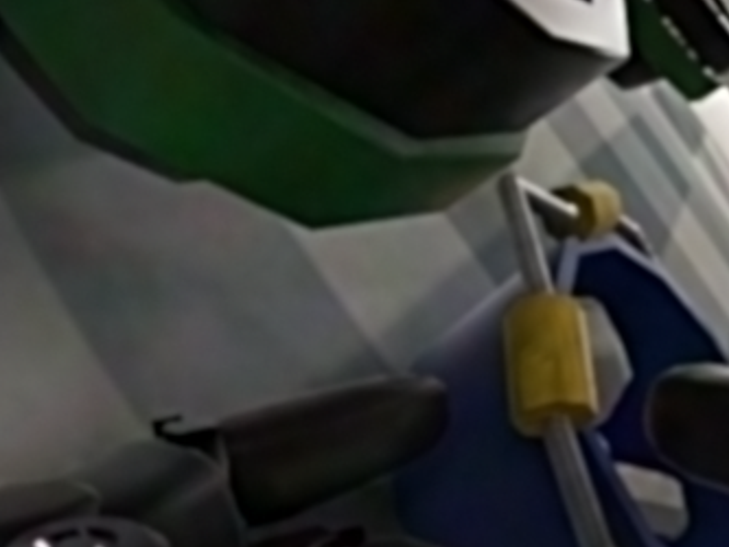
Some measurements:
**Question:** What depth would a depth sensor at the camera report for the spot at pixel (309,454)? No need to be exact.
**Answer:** The camera is separated from the spot at pixel (309,454) by 3 inches.

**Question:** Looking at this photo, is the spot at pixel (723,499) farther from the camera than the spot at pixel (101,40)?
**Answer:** Yes.

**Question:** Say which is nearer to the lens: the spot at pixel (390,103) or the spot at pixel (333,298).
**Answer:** Between the spot at pixel (333,298) and the spot at pixel (390,103), the nearer to the camera turns out to be the spot at pixel (390,103).

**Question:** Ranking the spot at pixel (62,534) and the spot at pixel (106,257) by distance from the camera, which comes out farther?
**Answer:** In terms of distance to the camera, between the spot at pixel (62,534) and the spot at pixel (106,257) the larger belongs to the spot at pixel (106,257).

